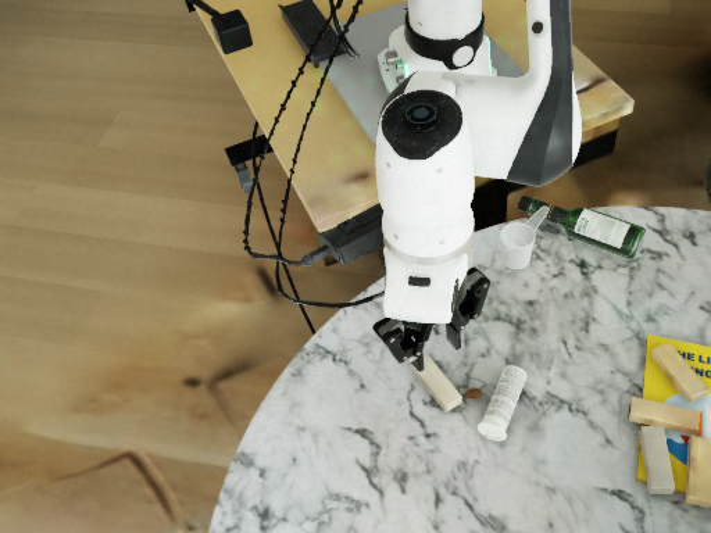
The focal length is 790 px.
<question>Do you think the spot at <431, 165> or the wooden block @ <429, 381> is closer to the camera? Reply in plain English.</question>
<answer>Comparing the spot at <431, 165> and the wooden block @ <429, 381>, the smaller distance from the camera belongs to the spot at <431, 165>.</answer>
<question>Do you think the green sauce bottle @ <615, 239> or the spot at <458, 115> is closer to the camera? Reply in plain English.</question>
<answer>Comparing the green sauce bottle @ <615, 239> and the spot at <458, 115>, the smaller distance from the camera belongs to the spot at <458, 115>.</answer>
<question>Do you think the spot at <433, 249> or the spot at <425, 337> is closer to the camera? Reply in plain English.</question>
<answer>Comparing the spot at <433, 249> and the spot at <425, 337>, the smaller distance from the camera belongs to the spot at <433, 249>.</answer>
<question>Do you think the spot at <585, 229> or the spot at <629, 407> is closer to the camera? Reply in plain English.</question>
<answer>Comparing the spot at <585, 229> and the spot at <629, 407>, the smaller distance from the camera belongs to the spot at <629, 407>.</answer>
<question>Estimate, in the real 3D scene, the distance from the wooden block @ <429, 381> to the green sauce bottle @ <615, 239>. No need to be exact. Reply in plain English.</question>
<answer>distance from the wooden block @ <429, 381> to the green sauce bottle @ <615, 239> is roughly 13 inches</answer>
